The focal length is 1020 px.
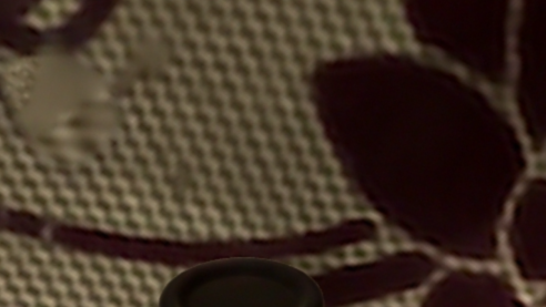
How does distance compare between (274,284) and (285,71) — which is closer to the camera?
(274,284)

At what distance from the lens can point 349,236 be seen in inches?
6.17

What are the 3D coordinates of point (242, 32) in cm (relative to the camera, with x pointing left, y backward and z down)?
(0.4, -14.9, -1.8)

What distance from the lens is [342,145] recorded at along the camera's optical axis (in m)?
0.15

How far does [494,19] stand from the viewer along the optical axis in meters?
0.14

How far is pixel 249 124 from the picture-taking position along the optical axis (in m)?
0.15

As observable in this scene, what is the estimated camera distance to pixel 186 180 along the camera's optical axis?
0.15 metres

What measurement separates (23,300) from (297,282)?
6.7 cm

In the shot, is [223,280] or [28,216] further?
[28,216]

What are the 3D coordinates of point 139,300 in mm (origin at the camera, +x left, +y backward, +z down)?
(21, -162, 24)

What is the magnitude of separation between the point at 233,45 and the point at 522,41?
0.04 metres

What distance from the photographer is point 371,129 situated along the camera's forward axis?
0.492 ft

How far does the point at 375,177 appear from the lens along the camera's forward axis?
0.15 m

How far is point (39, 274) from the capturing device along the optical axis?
16.1 centimetres

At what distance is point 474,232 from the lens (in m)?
0.16

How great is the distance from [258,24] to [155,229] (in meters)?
0.04

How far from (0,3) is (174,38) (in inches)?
0.99

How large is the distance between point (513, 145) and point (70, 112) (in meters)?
0.07

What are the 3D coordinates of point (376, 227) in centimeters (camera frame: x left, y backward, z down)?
(-1.6, -15.7, 1.2)
